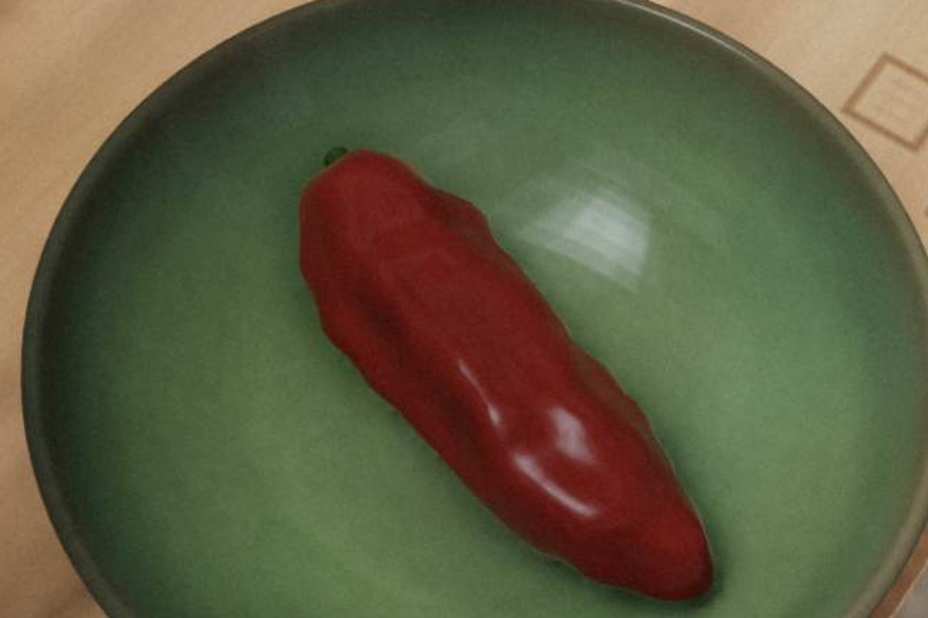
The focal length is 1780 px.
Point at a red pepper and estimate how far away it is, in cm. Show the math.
Location: (570, 480)
Edges: (316, 174), (685, 600)
Size in pixels = √((685 − 316)² + (600 − 174)²) = 564 px
Physical size ≈ 13.2 cm
Depth = focal length × physical size ÷ size in pixels = 1780 × 13.2 ÷ 564 = 41.7 cm
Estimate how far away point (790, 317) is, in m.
0.429
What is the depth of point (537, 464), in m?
0.390
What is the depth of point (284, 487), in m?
0.420
